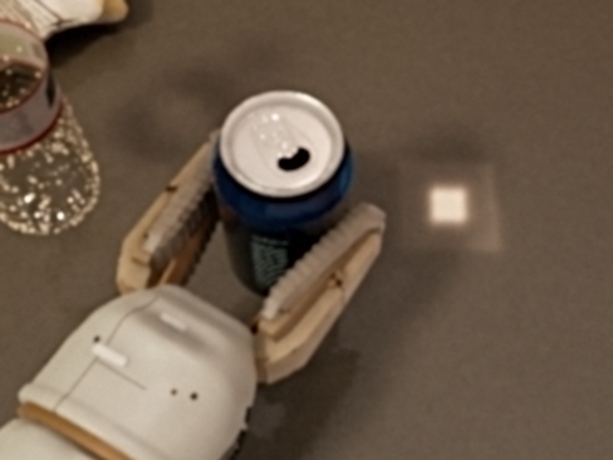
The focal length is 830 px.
Behind point <362, 434>, at a greater camera distance, sits point <193, 141>, by 9.4 cm.
In this image, the depth of point <88, 128> is roughly 58.4 cm.
Taking depth into account, the dark blue soda can at <274, 223> and point <88, 128> are 25.0 cm apart.
The picture puts point <434, 85> at a depth of 60.4 cm.
The distance from the camera to point <384, 334> is 51.4 cm.
The distance of point <384, 334> from point <416, 341> is about 2.0 cm.
Taking depth into account, point <434, 85> and point <362, 434> are 26.3 cm apart.
